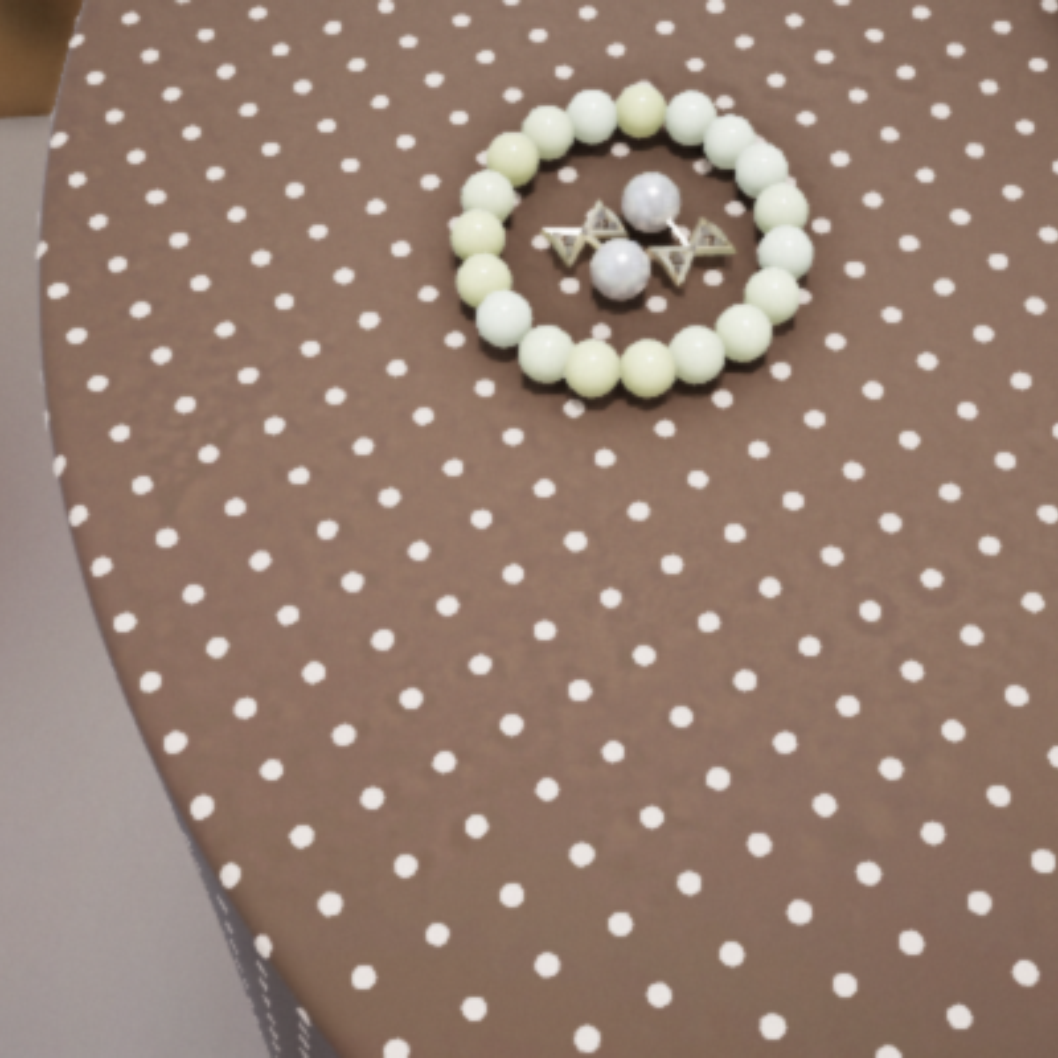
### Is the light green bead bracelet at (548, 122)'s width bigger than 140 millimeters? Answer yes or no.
No.

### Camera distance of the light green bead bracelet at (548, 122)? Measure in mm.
318 millimeters.

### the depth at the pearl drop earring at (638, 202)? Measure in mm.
308 millimeters.

